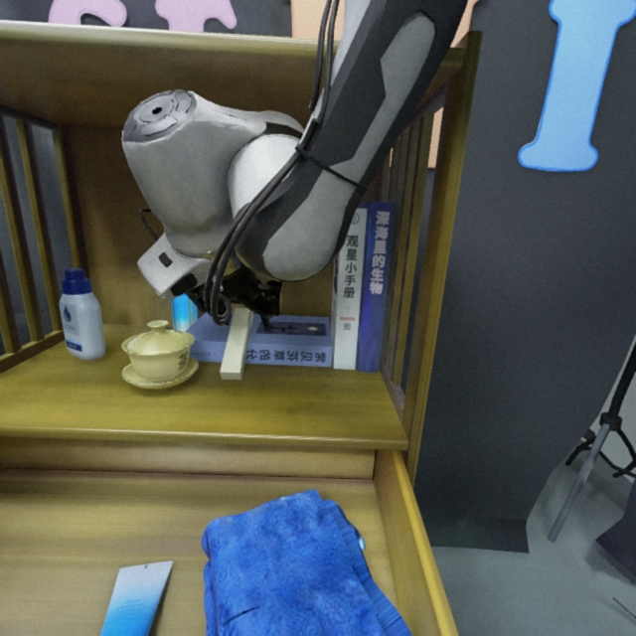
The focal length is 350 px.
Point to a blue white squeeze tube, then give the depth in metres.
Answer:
(133, 586), 0.351 metres

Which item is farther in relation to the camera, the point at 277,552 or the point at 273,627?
the point at 277,552

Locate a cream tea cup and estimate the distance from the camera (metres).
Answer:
(171, 362), 0.476 metres

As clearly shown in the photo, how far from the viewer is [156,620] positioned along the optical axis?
33.5 cm

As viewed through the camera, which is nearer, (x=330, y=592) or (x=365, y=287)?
(x=330, y=592)

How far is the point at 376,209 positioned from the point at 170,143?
296 mm

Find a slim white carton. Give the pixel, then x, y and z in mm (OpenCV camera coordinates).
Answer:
(235, 342), at (-130, 38, 557)

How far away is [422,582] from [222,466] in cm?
31.2

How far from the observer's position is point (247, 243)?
11.61 inches

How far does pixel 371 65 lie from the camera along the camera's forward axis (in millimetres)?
217

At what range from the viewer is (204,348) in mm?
582

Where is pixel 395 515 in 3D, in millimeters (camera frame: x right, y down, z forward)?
(84, 215, 387)

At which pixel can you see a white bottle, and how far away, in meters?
(87, 334), 0.554 meters

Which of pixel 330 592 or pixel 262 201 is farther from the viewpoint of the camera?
pixel 330 592

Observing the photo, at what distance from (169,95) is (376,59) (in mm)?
187

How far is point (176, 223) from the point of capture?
1.140 ft

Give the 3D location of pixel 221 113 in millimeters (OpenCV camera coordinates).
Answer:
(-85, -178, 310)

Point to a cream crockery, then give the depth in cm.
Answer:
[166, 340], 48.0 cm

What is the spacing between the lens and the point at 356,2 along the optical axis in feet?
0.692

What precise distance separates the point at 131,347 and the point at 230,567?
0.964 ft

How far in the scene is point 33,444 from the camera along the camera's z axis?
49.2cm

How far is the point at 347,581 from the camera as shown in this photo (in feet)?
1.030
